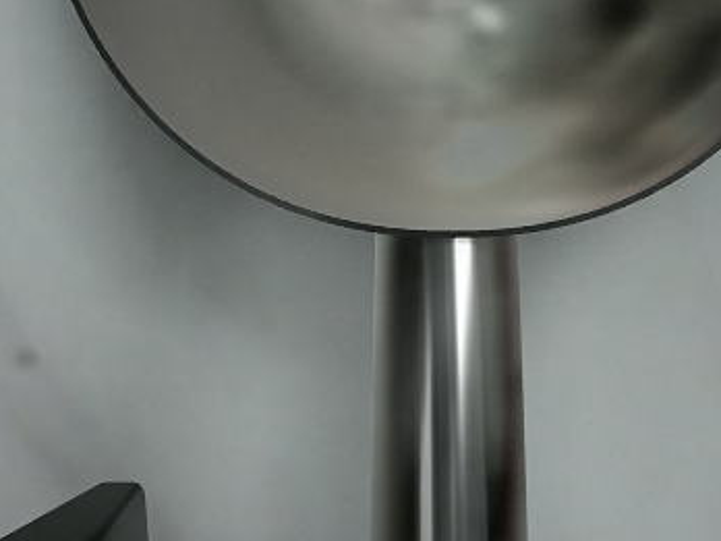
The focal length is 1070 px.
In this photo, of point x=336, y=115 and point x=475, y=479, the more distant one is point x=336, y=115.
The depth at point x=195, y=117 is 5.4 inches.
The camera sees point x=137, y=332 at a depth of 6.9 inches.
